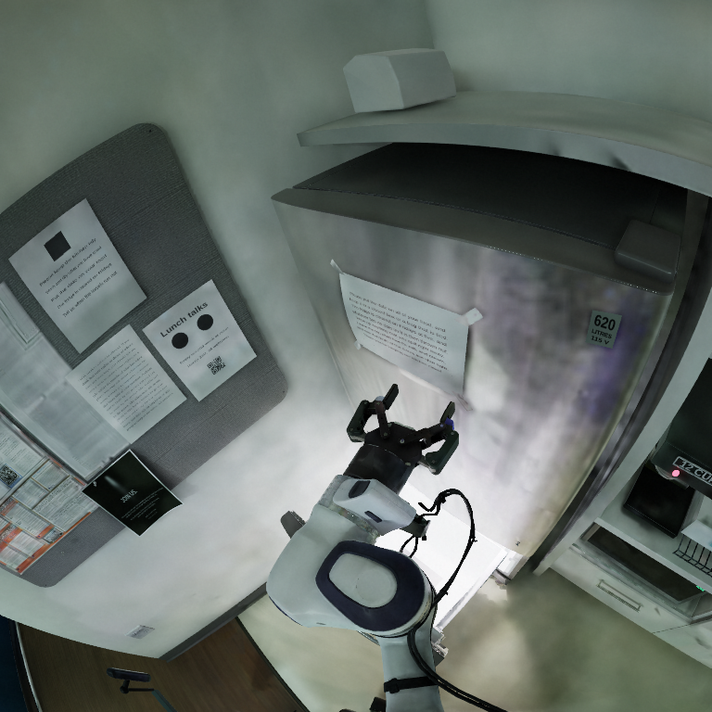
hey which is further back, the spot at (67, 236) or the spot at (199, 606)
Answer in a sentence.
Of the spot at (67, 236) and the spot at (199, 606), the camera is farther from the spot at (199, 606).
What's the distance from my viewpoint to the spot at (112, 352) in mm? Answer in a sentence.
The camera sees the spot at (112, 352) at a depth of 732 mm.
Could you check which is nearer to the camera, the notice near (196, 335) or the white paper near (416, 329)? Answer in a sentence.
Of the white paper near (416, 329) and the notice near (196, 335), the one nearer the lens is the white paper.
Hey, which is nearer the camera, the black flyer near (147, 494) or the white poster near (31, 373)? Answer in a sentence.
Of the black flyer near (147, 494) and the white poster near (31, 373), the lower depth value goes to the white poster.
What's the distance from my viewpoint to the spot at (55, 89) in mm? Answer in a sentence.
The depth of the spot at (55, 89) is 401 mm.
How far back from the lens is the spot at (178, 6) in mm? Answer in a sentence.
The range from the camera to the spot at (178, 6) is 458 mm.
